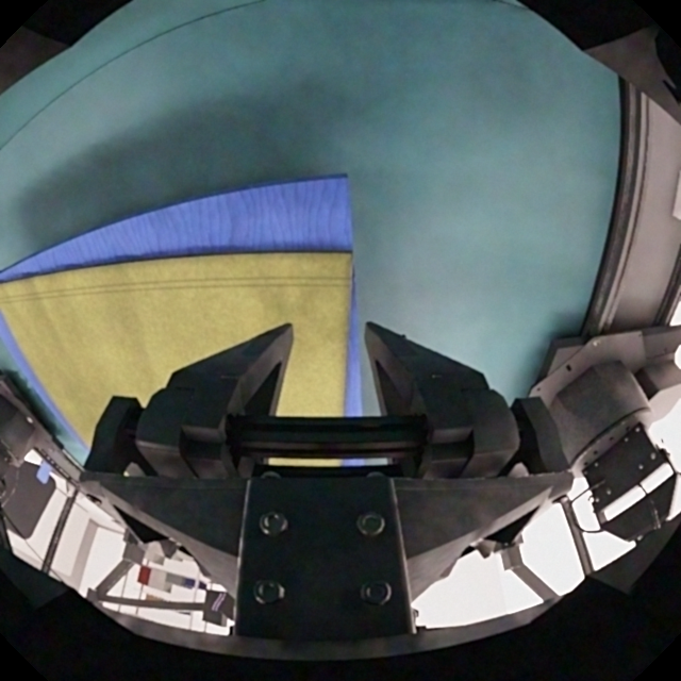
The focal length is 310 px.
Projected onto the approach axis, the distance from the fingertips to the board at column 249, row 211 comes to 0.6 inches.
Projected onto the approach axis, the distance from the fingertips to the surface at column 270, row 276 comes to 0.4 inches.
Projected onto the approach axis, the distance from the fingertips to the surface at column 106, row 193 comes to 3.5 inches.
Projected onto the approach axis, the distance from the fingertips to the surface at column 361, row 69 comes to 3.4 inches.
Lining my fingers up with the board at column 249, row 211 takes a sideways move of 1.5 inches to the left.
